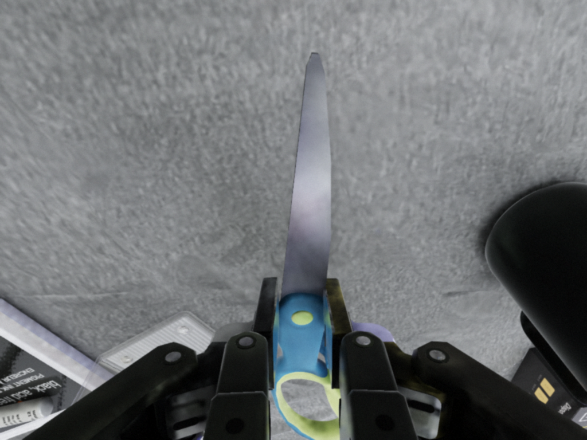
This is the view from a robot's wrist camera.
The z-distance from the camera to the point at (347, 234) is twenty-one centimetres.
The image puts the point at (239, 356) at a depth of nine centimetres.
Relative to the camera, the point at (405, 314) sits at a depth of twenty-seven centimetres.
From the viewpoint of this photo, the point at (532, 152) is twenty centimetres away.
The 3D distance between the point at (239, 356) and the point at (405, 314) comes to twenty-one centimetres.
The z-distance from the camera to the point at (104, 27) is thirteen centimetres.
